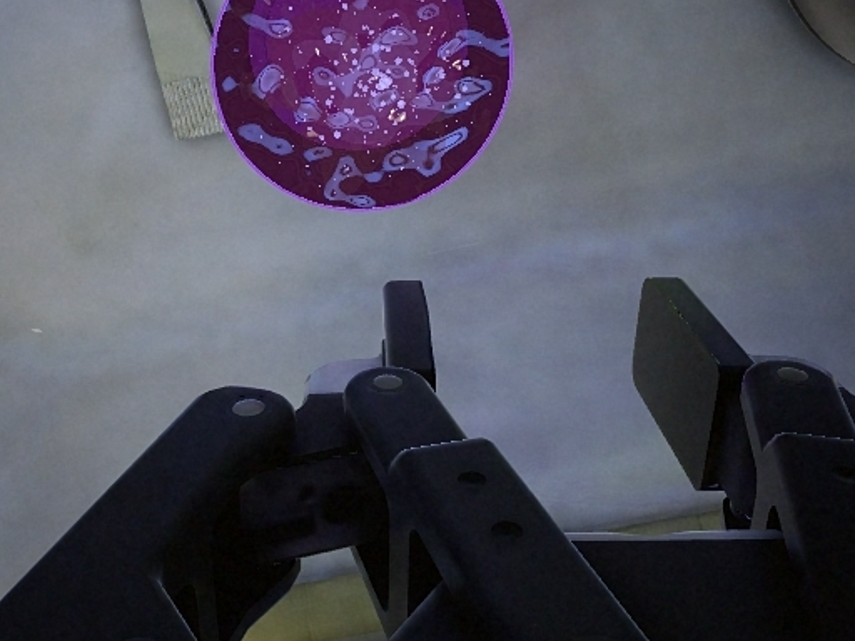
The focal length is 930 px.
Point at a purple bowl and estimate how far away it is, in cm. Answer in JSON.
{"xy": [348, 65], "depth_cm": 37.5}
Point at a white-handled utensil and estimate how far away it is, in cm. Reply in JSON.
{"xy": [176, 39], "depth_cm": 40.0}
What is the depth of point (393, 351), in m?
0.14
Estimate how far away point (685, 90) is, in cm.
43.5
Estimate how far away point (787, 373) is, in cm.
12.6
